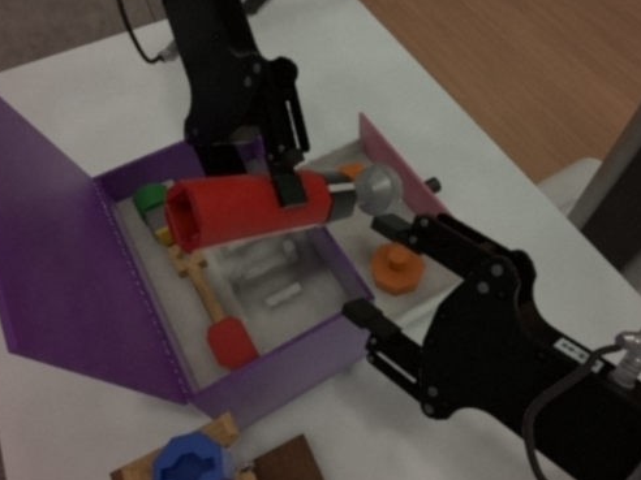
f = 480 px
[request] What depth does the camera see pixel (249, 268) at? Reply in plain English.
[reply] The z-distance from the camera to pixel (249, 268) is 409mm.
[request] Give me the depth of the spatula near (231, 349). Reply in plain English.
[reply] From where the picture was taken, the spatula near (231, 349) is about 349mm away.
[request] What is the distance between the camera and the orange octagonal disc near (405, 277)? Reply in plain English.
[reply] The depth of the orange octagonal disc near (405, 277) is 448mm.
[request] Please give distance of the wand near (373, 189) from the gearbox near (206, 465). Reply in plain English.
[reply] The Euclidean distance from the wand near (373, 189) to the gearbox near (206, 465) measures 202mm.
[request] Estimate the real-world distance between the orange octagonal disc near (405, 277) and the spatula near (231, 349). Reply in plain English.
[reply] A straight line from the orange octagonal disc near (405, 277) to the spatula near (231, 349) would be 180mm long.
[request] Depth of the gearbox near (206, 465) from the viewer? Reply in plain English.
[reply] In camera coordinates, the gearbox near (206, 465) has a depth of 244mm.
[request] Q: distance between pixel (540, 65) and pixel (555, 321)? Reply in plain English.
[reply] The vector from pixel (540, 65) to pixel (555, 321) has a length of 1574mm.
